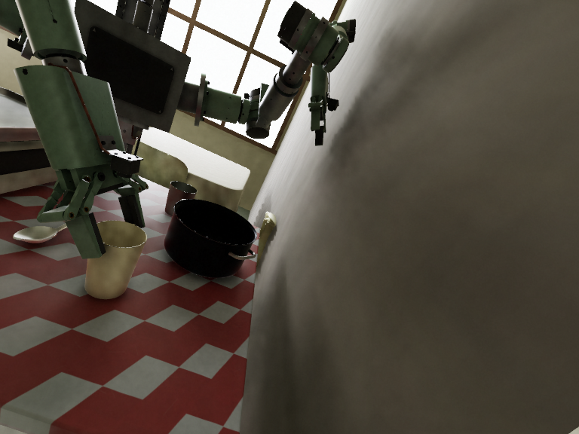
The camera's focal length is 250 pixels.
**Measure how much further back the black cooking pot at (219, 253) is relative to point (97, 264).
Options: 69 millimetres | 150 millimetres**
150 millimetres

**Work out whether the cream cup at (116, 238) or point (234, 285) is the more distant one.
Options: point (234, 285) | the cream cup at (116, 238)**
point (234, 285)

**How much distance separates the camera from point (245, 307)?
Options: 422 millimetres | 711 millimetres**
422 millimetres

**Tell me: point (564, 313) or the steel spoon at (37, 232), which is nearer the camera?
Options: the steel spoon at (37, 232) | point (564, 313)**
point (564, 313)

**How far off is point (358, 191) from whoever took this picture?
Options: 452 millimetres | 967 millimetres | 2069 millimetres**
452 millimetres

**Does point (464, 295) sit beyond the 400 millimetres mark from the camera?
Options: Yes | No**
No

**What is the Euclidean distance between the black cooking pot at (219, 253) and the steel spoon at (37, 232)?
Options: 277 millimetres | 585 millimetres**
277 millimetres

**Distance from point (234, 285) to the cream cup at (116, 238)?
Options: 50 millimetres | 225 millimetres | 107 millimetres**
225 millimetres

